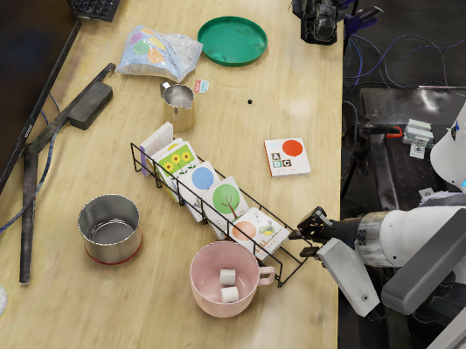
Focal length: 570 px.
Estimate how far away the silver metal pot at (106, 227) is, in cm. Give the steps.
True span ≈ 13.6 cm
Opposite edges: (102, 195), (119, 264)
Span in the image = √((119 - 102)² + (264 - 195)²) = 71 px
Depth = focal length × true span / span in the image = 570 × 13.6 / 71 = 109.2 cm
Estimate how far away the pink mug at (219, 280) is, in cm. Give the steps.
True span ≈ 13.3 cm
Opposite edges: (197, 303), (250, 251)
Span in the image = √((250 - 197)² + (303 - 251)²) = 74 px
Depth = focal length × true span / span in the image = 570 × 13.3 / 74 = 102.4 cm
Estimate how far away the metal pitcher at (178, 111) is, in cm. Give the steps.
True span ≈ 10.9 cm
Opposite edges: (176, 84), (180, 132)
Span in the image = √((180 - 176)² + (132 - 84)²) = 48 px
Depth = focal length × true span / span in the image = 570 × 10.9 / 48 = 129.4 cm
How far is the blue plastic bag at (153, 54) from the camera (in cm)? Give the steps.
True span ≈ 18.1 cm
Opposite edges: (123, 47), (195, 64)
Span in the image = √((195 - 123)² + (64 - 47)²) = 74 px
Depth = focal length × true span / span in the image = 570 × 18.1 / 74 = 139.4 cm
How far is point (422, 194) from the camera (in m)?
1.32
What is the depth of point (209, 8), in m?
1.60
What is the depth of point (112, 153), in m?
1.27
